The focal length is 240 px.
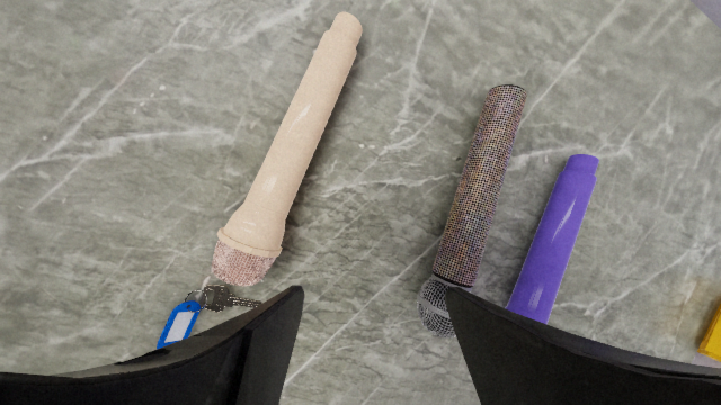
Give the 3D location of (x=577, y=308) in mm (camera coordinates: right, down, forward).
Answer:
(260, 128, 283)

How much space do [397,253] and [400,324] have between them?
2.97 inches

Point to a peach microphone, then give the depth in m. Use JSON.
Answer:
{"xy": [263, 237], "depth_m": 0.176}

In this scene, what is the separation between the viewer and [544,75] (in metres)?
0.255

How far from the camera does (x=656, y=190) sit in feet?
0.951

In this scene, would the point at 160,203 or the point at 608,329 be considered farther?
the point at 608,329

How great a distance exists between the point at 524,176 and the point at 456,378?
0.236 meters

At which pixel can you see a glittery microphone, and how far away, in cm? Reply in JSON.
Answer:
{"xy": [481, 168], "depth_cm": 21.2}

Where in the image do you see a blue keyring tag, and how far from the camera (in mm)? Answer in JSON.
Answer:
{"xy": [184, 326], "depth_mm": 206}

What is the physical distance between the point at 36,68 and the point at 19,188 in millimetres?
95

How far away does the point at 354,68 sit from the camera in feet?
0.727

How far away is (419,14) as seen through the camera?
228 mm

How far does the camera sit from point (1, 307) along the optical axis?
0.620 feet

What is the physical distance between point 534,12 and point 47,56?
1.441 feet

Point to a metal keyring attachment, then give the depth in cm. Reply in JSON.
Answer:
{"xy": [220, 299], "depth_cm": 21.2}

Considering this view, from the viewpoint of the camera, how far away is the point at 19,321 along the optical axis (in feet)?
0.628

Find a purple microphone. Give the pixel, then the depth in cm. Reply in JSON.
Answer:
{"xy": [541, 293], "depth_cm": 22.8}

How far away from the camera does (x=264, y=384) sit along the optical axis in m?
0.079

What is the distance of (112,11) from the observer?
0.188 metres

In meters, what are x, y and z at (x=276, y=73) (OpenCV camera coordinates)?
(-0.075, -0.115, 0.211)

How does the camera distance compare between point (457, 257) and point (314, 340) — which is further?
point (314, 340)

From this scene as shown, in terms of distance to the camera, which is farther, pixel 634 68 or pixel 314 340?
pixel 634 68
